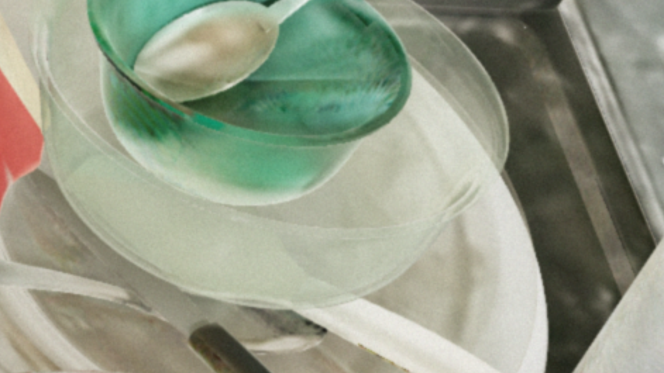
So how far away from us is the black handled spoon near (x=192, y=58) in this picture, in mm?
From where the picture was taken, the black handled spoon near (x=192, y=58) is about 1205 mm away.
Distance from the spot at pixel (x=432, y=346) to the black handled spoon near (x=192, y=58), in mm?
Straight-line distance, the black handled spoon near (x=192, y=58) to the spot at pixel (x=432, y=346): 147 mm.
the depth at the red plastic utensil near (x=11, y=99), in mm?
The red plastic utensil near (x=11, y=99) appears at a camera distance of 1137 mm.
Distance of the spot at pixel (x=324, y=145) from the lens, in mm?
Along the camera's viewing axis, the spot at pixel (x=324, y=145) is 1130 mm out.
